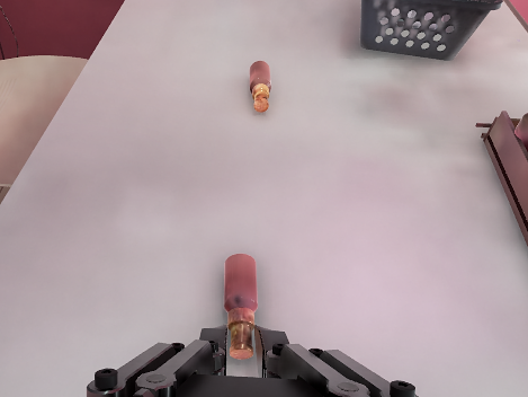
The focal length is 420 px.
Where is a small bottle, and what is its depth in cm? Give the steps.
Position in the image: (234, 267)
Edges: (240, 254), (240, 359)
Span in the image = 359 - 254 = 105 px
Physical span ≈ 5.8 cm
Depth = focal length · physical span / span in the image = 420 · 5.8 / 105 = 23.2 cm
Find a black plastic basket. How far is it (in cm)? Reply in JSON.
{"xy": [372, 12], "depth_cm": 39.2}
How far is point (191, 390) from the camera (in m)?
0.122
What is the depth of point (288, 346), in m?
0.143
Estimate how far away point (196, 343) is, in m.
0.145
